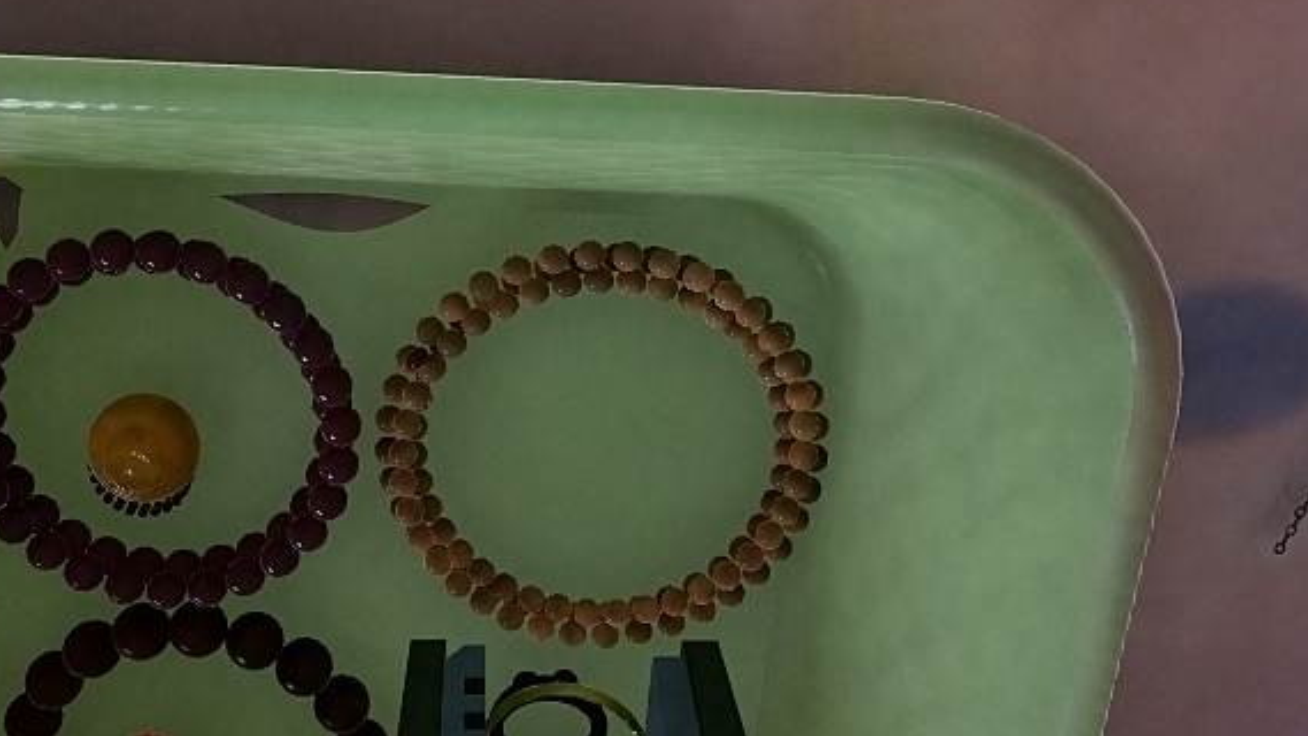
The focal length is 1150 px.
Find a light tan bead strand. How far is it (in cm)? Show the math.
Position in the image: (394, 477)
Edges: (377, 443), (810, 443)
Span in pixels = 810 − 377 = 433 px
Actual span ≈ 6.2 cm
Distance = focal length × actual span / span in pixels = 1150 × 6.2 / 433 = 16.5 cm
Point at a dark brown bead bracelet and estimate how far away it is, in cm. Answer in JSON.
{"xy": [205, 638], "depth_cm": 17.5}
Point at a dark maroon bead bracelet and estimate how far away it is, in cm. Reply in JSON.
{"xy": [49, 550], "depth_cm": 16.9}
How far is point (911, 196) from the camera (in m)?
0.13
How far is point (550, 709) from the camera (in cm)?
19.0
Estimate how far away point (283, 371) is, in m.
0.17
